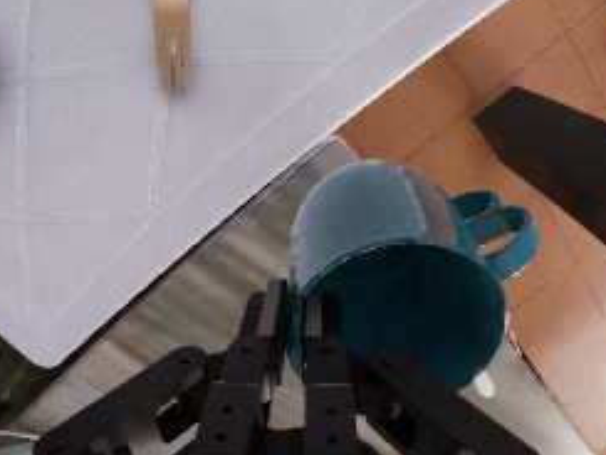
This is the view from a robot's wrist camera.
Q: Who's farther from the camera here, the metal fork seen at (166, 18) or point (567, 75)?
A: Point (567, 75).
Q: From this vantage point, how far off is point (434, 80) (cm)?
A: 104.2 cm.
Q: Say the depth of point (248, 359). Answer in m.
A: 0.134 m.
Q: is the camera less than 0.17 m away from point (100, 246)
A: No.
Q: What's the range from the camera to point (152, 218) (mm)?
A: 343 mm.
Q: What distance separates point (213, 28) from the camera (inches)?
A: 11.2 in.
